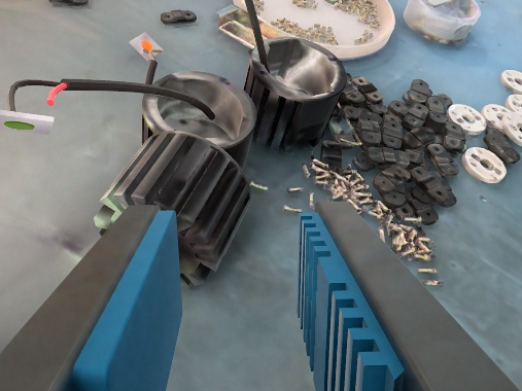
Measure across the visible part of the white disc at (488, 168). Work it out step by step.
Actual span ≈ 2.6 cm
Opposite edges: (464, 152), (503, 178)
Span in pixels = sqrt((503 - 464)^2 + (178 - 152)^2) = 47 px
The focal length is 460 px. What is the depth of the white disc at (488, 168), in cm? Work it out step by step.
Depth = focal length * actual span / span in pixels = 460 * 2.6 / 47 = 25.4 cm
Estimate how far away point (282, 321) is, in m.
0.19
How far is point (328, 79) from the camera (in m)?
0.24
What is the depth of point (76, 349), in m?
0.04
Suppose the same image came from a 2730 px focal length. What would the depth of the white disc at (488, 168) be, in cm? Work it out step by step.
Depth = focal length * actual span / span in pixels = 2730 * 2.6 / 47 = 151.0 cm
